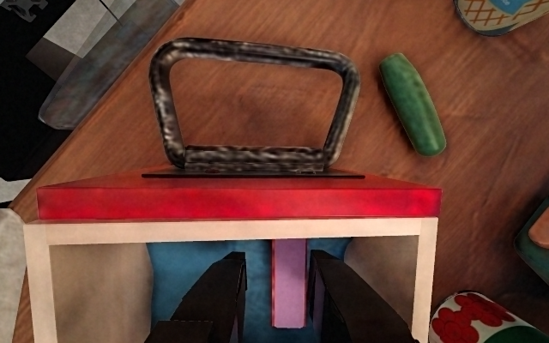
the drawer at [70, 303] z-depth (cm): 6
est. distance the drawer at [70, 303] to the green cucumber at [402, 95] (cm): 18
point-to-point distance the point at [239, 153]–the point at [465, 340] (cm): 20
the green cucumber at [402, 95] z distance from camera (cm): 13
